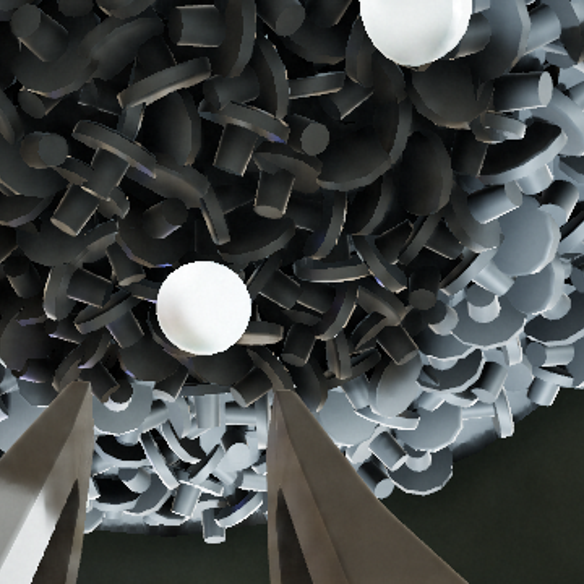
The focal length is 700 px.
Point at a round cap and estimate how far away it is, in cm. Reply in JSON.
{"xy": [211, 315], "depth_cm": 11.6}
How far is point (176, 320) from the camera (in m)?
0.116
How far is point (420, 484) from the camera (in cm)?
16.1
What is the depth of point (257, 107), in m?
0.112
